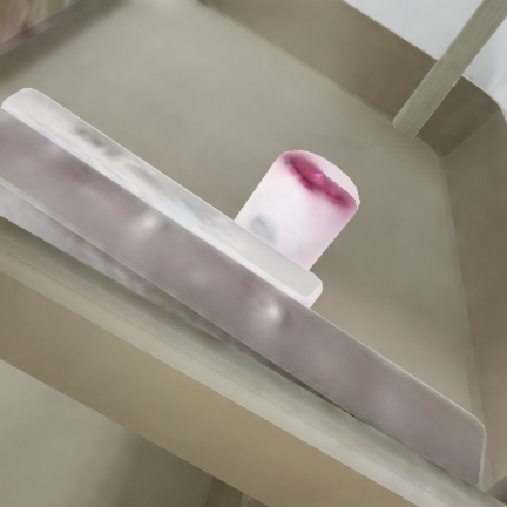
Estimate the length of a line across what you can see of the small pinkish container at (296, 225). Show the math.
True size ≈ 2.9 cm
Edges: (273, 247), (331, 163)
Size in pixels = √((331 − 273)² + (247 − 163)²) = 102 px
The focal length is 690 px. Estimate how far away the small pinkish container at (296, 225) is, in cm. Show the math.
Distance = focal length × true size / size in pixels = 690 × 2.9 / 102 = 19.6 cm
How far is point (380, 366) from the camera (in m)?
0.17
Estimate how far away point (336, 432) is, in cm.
13.5
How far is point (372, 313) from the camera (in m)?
0.26
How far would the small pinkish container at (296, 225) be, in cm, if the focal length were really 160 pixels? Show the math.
Distance = focal length × true size / size in pixels = 160 × 2.9 / 102 = 4.5 cm
